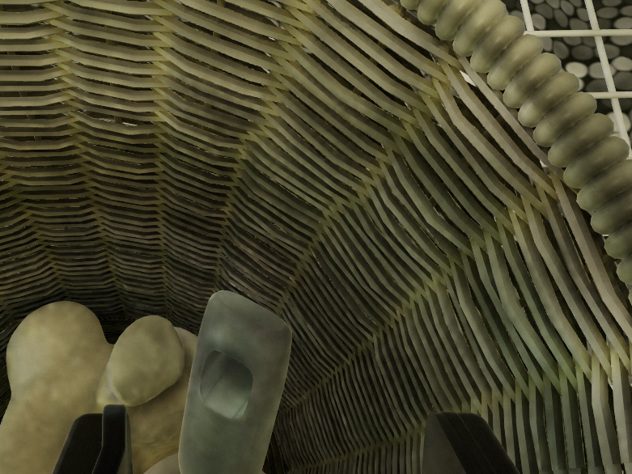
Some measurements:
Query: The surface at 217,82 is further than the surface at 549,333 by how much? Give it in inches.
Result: 1.6 inches.
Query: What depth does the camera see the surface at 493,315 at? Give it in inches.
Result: 7.1 inches.
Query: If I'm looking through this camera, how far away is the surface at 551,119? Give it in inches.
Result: 5.5 inches.
